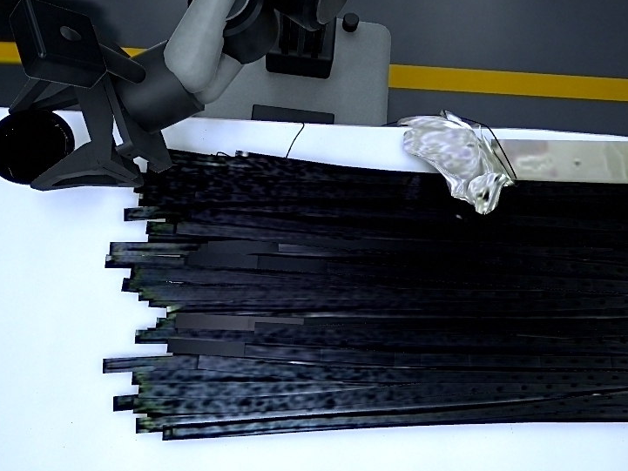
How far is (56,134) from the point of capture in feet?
1.275

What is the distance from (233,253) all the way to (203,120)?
151mm

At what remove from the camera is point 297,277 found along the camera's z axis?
0.481 metres

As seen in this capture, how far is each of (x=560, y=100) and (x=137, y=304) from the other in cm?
143.5

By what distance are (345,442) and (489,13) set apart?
1468 mm

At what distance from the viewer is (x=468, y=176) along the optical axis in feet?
1.597

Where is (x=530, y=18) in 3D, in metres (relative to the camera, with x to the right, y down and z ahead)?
(0.682, -0.685, 1.506)

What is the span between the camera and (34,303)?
1.497ft

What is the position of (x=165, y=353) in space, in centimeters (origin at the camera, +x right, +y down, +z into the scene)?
(-14.3, 11.4, 45.8)

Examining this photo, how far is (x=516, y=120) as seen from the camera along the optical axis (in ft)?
4.675

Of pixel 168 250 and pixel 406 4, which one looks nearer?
pixel 168 250

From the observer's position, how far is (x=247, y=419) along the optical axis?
0.448m

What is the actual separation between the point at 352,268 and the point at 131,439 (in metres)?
0.262

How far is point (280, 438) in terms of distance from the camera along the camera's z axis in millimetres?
451

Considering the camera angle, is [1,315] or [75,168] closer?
[75,168]

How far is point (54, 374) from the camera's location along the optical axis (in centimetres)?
44.5

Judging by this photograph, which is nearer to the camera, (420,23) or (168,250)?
(168,250)

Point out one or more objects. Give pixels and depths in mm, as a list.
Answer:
- black strap (209, 323): 459 mm
- black straps (503, 282): 497 mm
- crumpled sheet (483, 184): 482 mm
